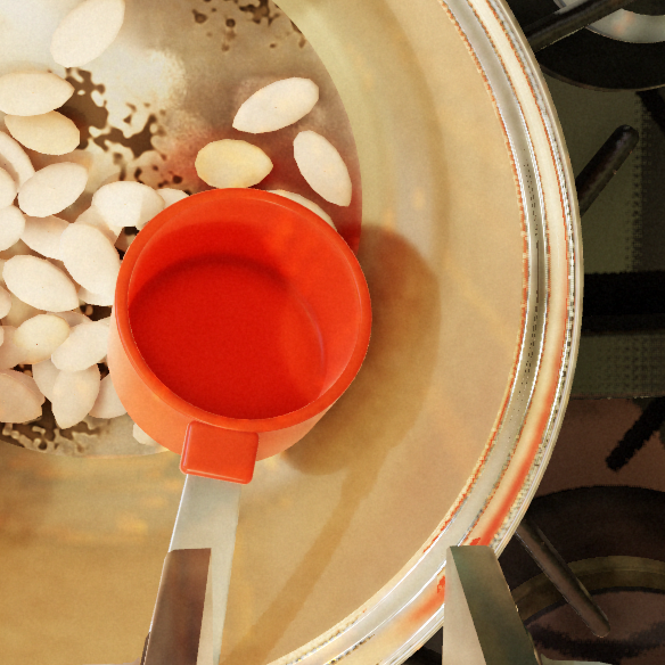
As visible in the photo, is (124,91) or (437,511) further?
(124,91)

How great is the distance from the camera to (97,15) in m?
0.271

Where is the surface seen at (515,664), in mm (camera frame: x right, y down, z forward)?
(20, 37, 140)

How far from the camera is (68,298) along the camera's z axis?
0.934ft

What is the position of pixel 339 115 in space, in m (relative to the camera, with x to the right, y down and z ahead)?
(0.002, -0.048, 0.282)

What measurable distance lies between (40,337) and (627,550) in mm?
194

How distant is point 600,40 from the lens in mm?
337

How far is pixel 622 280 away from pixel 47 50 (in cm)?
17.5

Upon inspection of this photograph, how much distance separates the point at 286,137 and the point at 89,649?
119mm

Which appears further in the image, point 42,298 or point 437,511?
point 42,298

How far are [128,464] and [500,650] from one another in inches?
6.89

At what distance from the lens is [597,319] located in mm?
345

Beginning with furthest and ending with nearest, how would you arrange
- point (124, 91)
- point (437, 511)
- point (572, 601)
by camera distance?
point (572, 601), point (124, 91), point (437, 511)

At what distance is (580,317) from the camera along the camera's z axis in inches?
8.30

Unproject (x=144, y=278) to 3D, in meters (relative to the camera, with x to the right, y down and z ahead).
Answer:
(-0.040, -0.012, 0.272)

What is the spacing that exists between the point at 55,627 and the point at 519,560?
164mm

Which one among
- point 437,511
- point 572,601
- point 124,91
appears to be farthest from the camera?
point 572,601

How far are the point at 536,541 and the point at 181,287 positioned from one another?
11.6 centimetres

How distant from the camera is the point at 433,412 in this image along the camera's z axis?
26.3cm

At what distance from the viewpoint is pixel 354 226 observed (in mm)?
290

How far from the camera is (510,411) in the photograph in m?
0.227

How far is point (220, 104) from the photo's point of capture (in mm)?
281

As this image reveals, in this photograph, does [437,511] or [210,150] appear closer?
[437,511]
